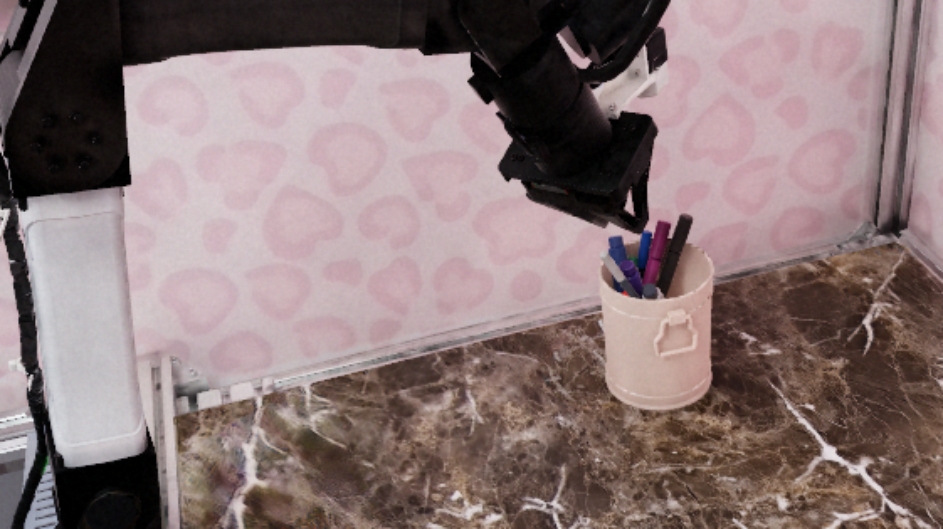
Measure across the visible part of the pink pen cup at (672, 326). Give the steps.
Real span ≈ 8.7 cm
Endpoints: (603, 331), (710, 324)
Apparent span = √((710 - 603)² + (331 - 324)²) = 107 px
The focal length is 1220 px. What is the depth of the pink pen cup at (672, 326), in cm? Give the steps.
Depth = focal length × real span / apparent span = 1220 × 8.7 / 107 = 99.2 cm
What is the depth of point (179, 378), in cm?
113.3
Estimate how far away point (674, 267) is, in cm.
101.5
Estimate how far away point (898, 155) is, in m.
1.191
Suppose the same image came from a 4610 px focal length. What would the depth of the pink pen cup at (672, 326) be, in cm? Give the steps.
Depth = focal length × real span / apparent span = 4610 × 8.7 / 107 = 374.8 cm
